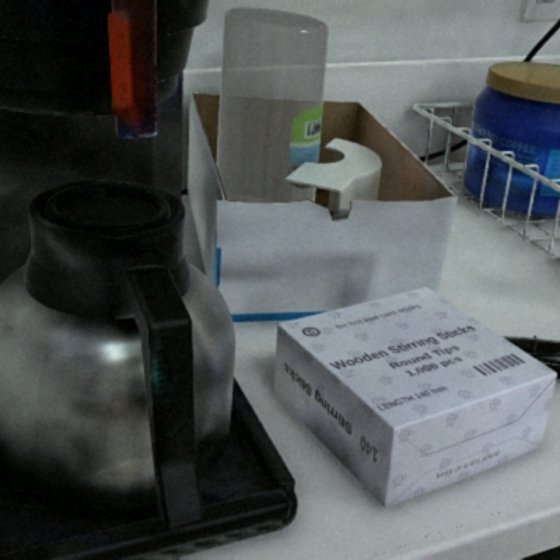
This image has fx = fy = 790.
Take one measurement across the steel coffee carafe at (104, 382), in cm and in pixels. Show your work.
Real size: about 16.1 cm
Opposite edges: (104, 512), (106, 246)
Size in the image = sqrt((106 - 104)^2 + (512 - 246)^2) = 266 px
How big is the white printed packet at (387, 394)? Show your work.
Real size: about 16.5 cm
Opposite edges: (305, 425), (517, 347)
Size in the image = sqrt((517 - 305)^2 + (425 - 347)^2) = 226 px
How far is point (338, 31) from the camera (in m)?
1.013
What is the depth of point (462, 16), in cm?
107.7
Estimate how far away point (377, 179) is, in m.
0.843
